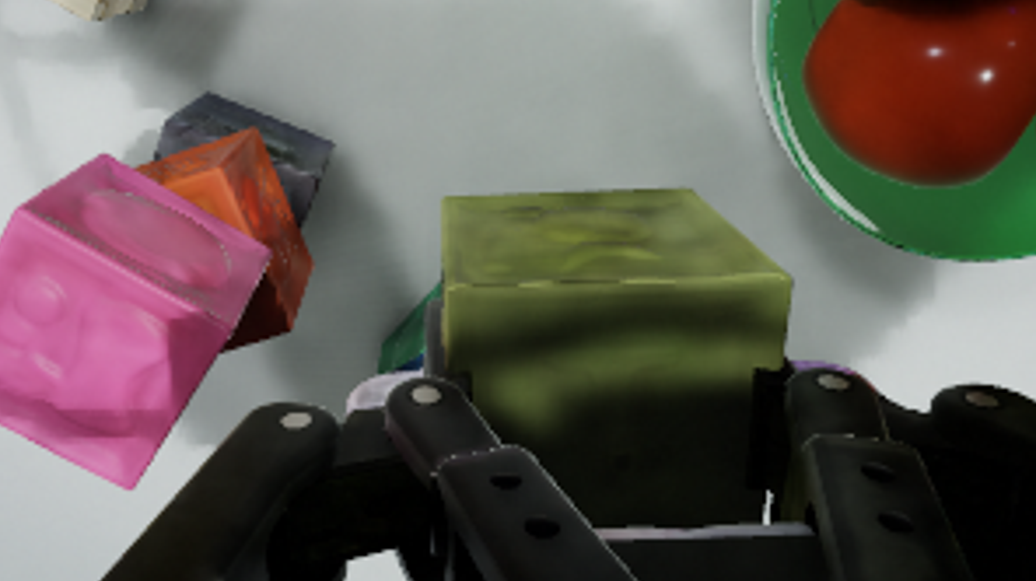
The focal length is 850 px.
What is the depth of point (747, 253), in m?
0.141
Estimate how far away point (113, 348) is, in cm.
19.5
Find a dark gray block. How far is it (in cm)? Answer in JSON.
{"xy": [309, 162], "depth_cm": 30.6}
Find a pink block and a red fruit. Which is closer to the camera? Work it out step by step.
Pink block: at (152, 292), depth ≈ 19.1 cm
Red fruit: at (929, 61), depth ≈ 25.5 cm
Comparison: 19.1 < 25.5
Closer to the camera: pink block
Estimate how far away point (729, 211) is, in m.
0.349
